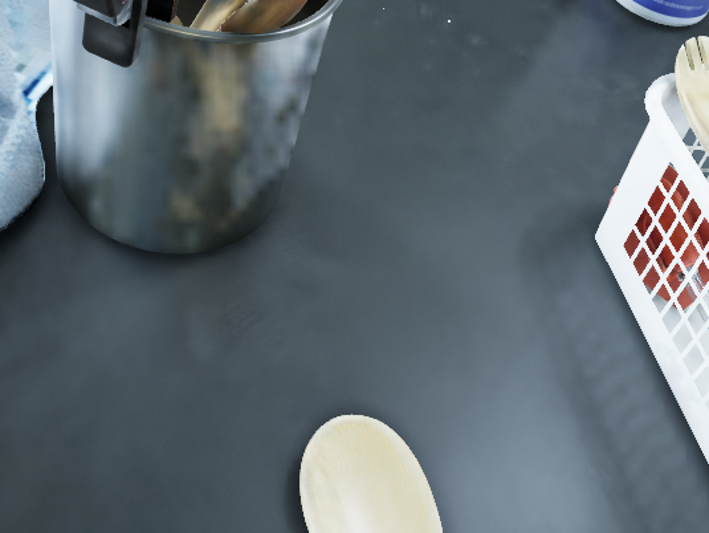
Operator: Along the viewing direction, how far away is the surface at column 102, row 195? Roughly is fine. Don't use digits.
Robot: forty-nine centimetres
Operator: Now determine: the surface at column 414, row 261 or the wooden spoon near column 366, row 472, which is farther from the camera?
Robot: the surface at column 414, row 261
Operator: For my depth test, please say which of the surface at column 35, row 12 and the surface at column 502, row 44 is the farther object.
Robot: the surface at column 502, row 44
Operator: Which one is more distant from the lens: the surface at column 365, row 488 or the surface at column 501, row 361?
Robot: the surface at column 501, row 361
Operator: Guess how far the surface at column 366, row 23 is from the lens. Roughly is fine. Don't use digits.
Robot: sixty-nine centimetres
